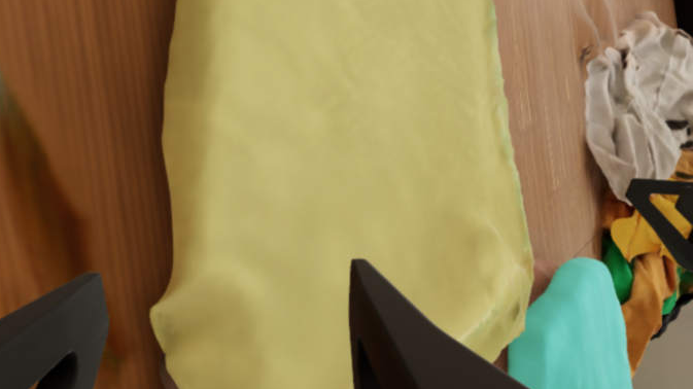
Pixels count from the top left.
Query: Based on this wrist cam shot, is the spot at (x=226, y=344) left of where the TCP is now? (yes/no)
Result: Yes.
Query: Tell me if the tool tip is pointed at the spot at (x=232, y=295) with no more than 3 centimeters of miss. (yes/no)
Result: No.
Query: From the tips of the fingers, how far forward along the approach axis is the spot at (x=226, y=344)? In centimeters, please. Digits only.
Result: 6.9
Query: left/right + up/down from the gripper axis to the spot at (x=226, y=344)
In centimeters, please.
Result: left by 1.3; down by 8.4
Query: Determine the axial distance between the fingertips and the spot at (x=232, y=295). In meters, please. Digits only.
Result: 0.074
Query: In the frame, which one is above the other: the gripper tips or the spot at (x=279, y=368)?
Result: The gripper tips.
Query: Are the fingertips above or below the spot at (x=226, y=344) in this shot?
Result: Above.
